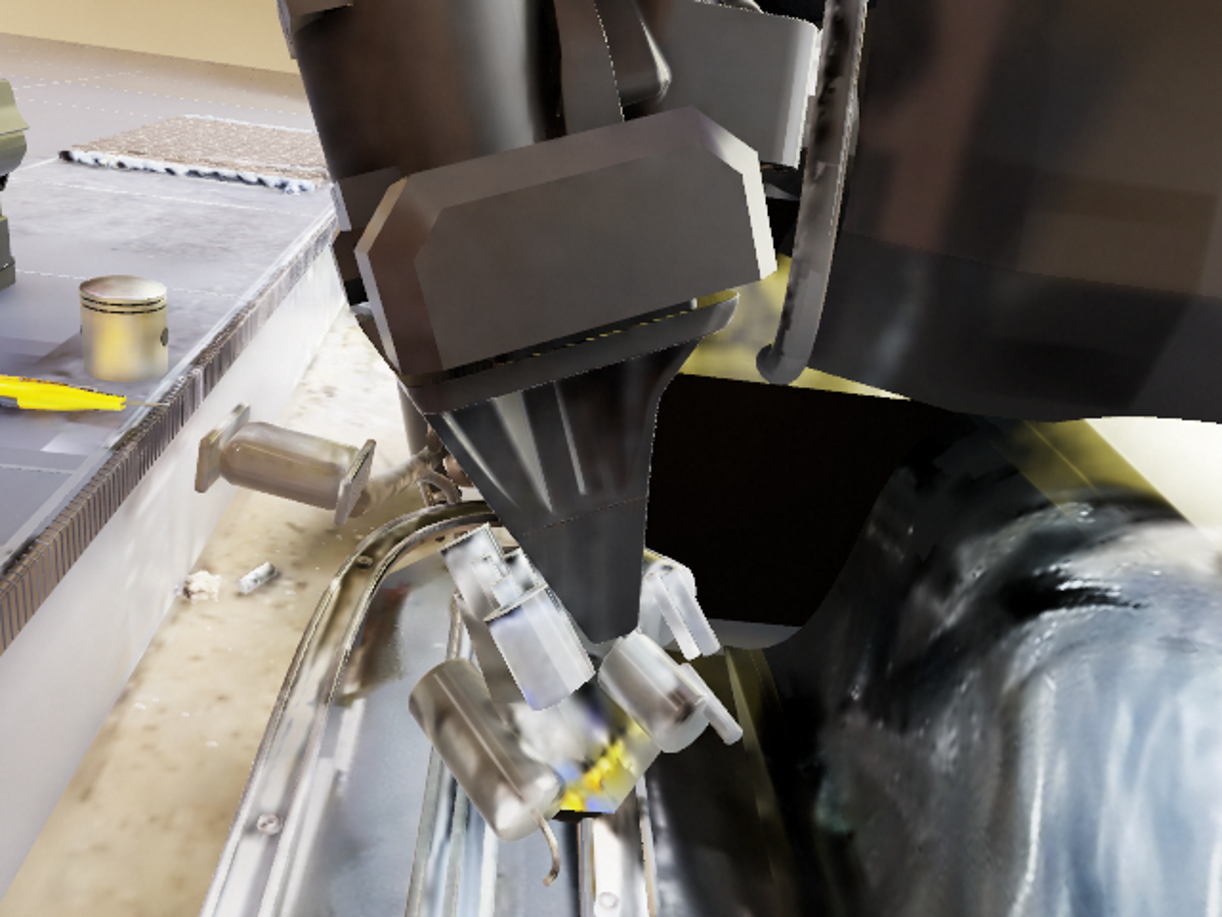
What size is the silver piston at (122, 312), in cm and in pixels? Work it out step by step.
True span: about 7.6 cm
Edges: (121, 275), (126, 381)
Span in pixels = sqrt((126 - 121)^2 + (381 - 275)^2) = 106 px
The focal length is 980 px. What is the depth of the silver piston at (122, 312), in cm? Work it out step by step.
Depth = focal length * true span / span in pixels = 980 * 7.6 / 106 = 70.3 cm
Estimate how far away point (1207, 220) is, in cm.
26.8
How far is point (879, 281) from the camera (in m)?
0.290
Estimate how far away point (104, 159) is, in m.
1.430
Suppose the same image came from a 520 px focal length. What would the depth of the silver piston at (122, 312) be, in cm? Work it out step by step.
Depth = focal length * true span / span in pixels = 520 * 7.6 / 106 = 37.3 cm
